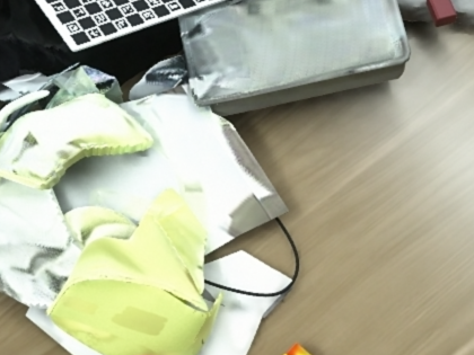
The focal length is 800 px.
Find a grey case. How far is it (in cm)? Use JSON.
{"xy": [315, 34], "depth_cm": 109.6}
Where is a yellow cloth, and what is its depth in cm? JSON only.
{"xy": [164, 268], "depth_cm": 96.5}
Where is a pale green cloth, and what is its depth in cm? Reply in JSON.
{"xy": [84, 123], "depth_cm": 104.8}
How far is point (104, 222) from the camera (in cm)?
105.0
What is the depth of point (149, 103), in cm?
110.4
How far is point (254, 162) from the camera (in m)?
1.068
